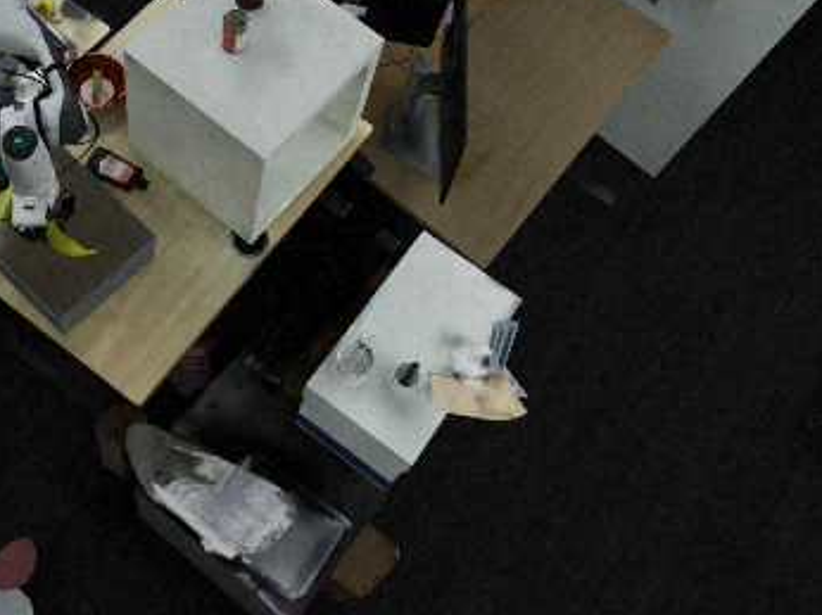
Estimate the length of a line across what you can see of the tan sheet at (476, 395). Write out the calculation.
True size: about 18.9 cm
Edge pixels: (435, 394), (517, 397)
Size in pixels = sqrt((517 - 435)^2 + (397 - 394)^2) = 82 px
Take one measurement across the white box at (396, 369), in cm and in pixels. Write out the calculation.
True size: about 57.9 cm
Edge pixels: (337, 455), (472, 263)
Size in pixels = sqrt((472 - 337)^2 + (455 - 263)^2) = 235 px
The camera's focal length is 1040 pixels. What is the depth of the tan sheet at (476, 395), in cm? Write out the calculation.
Distance = focal length * true size / size in pixels = 1040 * 18.9 / 82 = 239.7 cm
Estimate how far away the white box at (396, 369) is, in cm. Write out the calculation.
Distance = focal length * true size / size in pixels = 1040 * 57.9 / 235 = 256.2 cm
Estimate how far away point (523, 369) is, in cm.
348.1
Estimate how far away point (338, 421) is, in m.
2.392
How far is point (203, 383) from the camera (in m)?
3.267
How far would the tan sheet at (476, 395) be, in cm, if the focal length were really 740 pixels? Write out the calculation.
Distance = focal length * true size / size in pixels = 740 * 18.9 / 82 = 170.6 cm
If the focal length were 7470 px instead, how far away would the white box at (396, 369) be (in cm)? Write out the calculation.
Distance = focal length * true size / size in pixels = 7470 * 57.9 / 235 = 1840.5 cm
